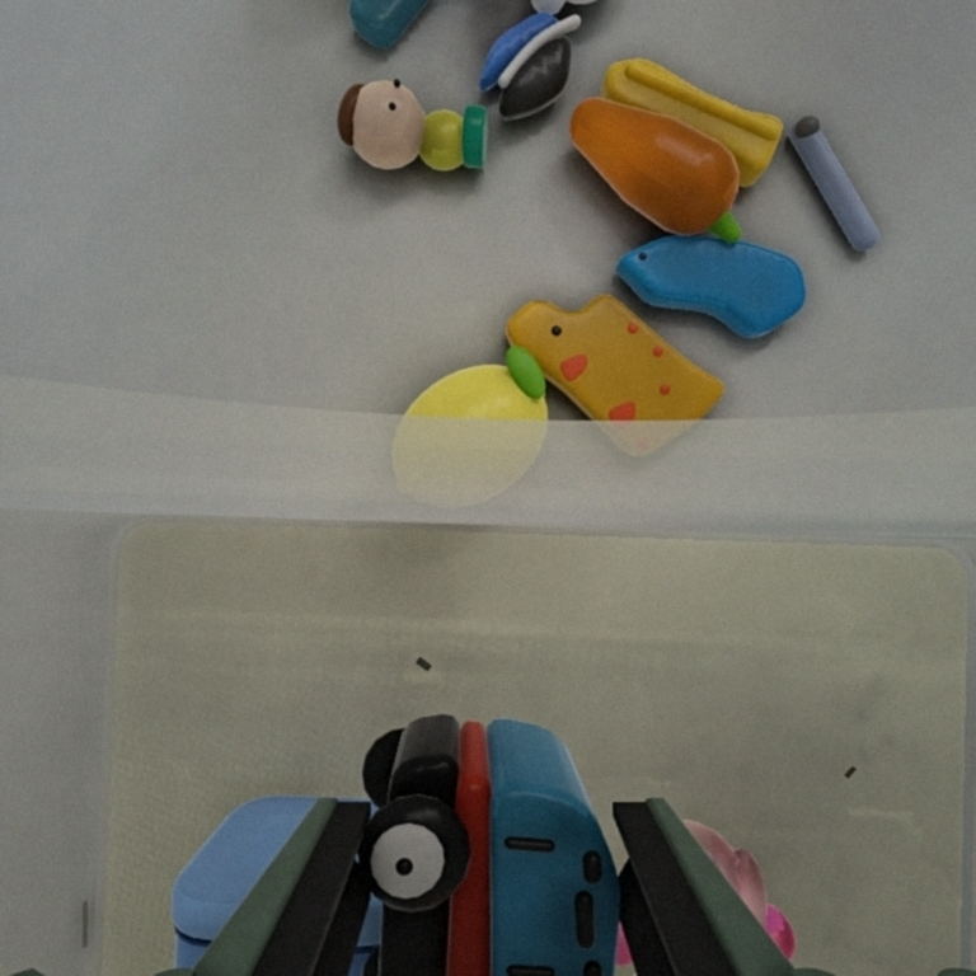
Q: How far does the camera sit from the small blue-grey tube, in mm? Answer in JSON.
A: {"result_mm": 209}
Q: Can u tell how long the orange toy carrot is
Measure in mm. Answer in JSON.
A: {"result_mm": 66}
